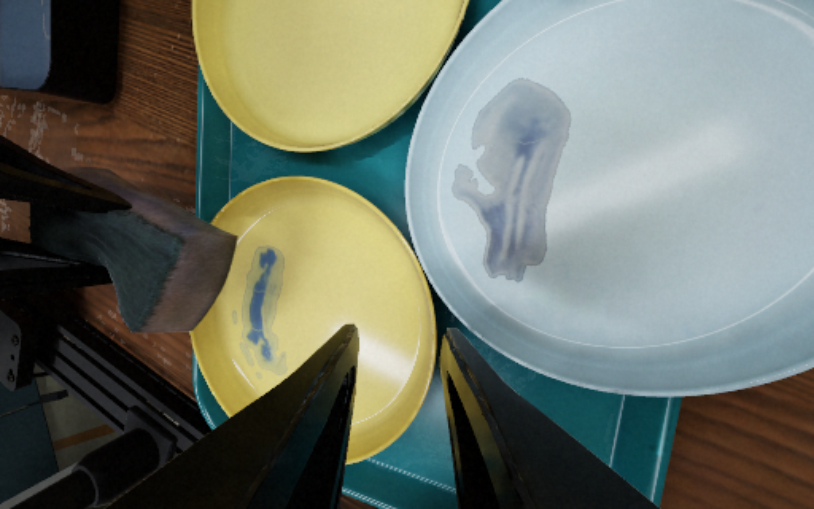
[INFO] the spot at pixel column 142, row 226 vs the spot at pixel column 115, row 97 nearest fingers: the spot at pixel column 142, row 226
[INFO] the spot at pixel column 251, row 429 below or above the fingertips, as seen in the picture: below
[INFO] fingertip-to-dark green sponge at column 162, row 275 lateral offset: left 0.097m
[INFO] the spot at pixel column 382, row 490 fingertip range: 0.151m
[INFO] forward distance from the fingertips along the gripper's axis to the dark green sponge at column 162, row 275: 0.025m
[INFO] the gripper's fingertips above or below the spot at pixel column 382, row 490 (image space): above
